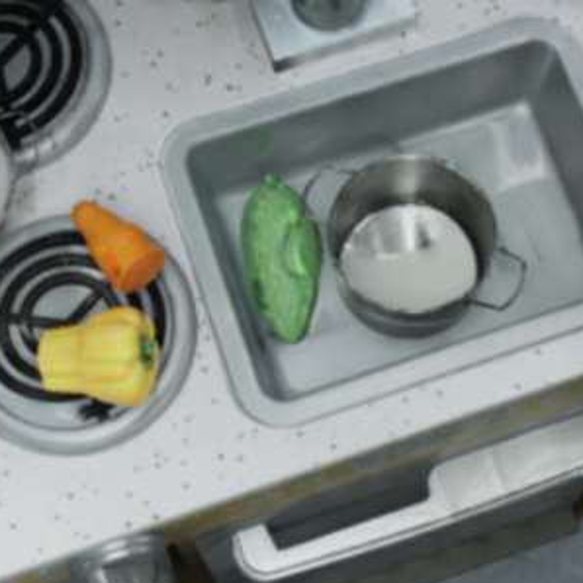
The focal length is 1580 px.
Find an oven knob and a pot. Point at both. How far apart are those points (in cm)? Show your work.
Oven knob: at (122, 576), depth ~ 88.3 cm
Pot: at (398, 245), depth ~ 96.3 cm
Gap in the image plane ~ 24.1 cm
Depth gap = 96.3 - 88.3 = 8.0 cm
Total distance = sqrt(gap in the image plane**2 + depth gap**2) = sqrt(24.1**2 + 8.0**2) = 25.4 cm
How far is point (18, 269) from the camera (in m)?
0.89
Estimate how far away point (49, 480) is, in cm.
85.1
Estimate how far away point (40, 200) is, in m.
0.92
